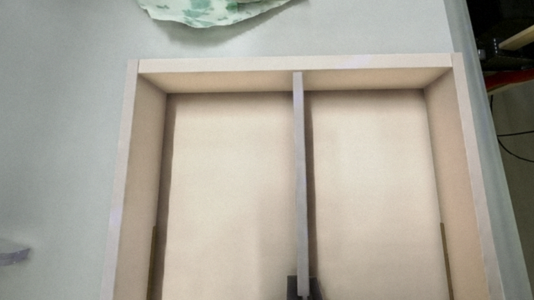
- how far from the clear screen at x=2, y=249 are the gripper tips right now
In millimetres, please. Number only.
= 199
